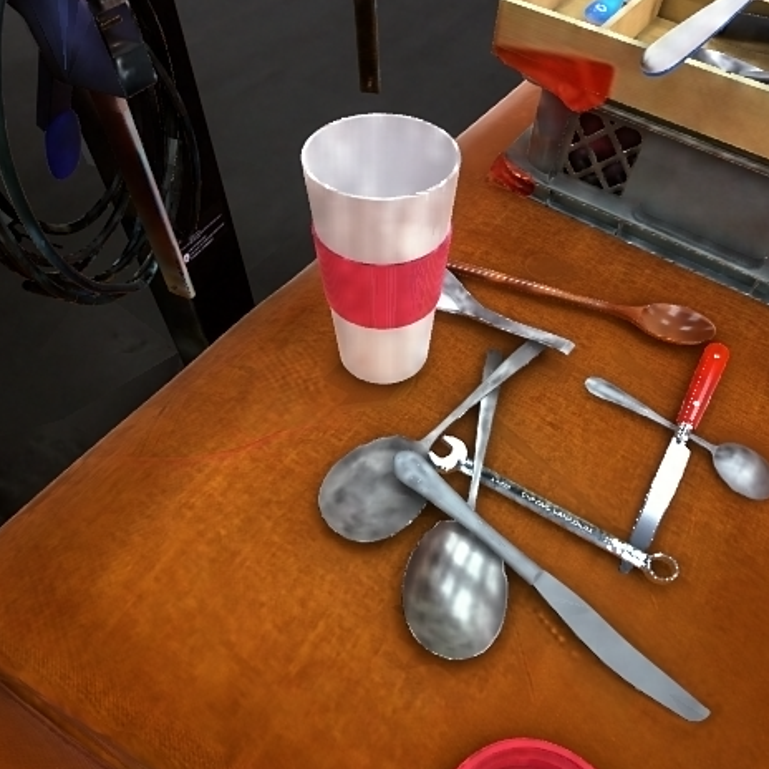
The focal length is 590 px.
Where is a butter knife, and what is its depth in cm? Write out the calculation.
Pixel: (683, 705)
Edge pixels: (394, 455), (695, 721)
Apparent size = √((695 - 394)² + (721 - 455)²) = 402 px
Actual size ≈ 22.2 cm
Depth = focal length × actual size / apparent size = 590 × 22.2 / 402 = 32.6 cm
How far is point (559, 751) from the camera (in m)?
0.284
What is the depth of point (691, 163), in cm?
48.5
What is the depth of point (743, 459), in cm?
40.4
